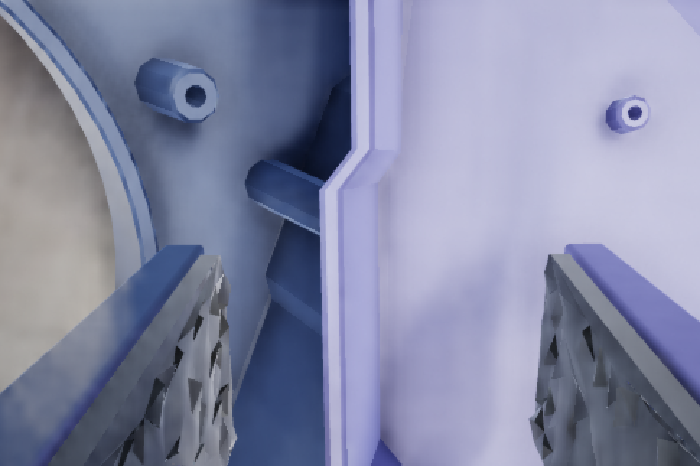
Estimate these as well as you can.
Is the gap between the fingertips and point (342, 31) smaller than 0.09 m? Answer: Yep.
